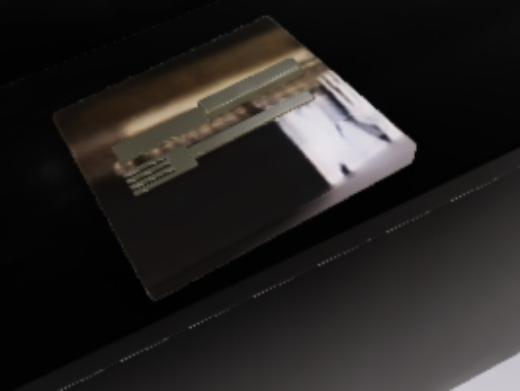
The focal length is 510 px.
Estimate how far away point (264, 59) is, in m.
0.373
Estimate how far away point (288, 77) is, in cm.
35.2
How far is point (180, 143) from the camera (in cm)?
33.8
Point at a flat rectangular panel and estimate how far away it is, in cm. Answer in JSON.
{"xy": [262, 178], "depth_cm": 31.3}
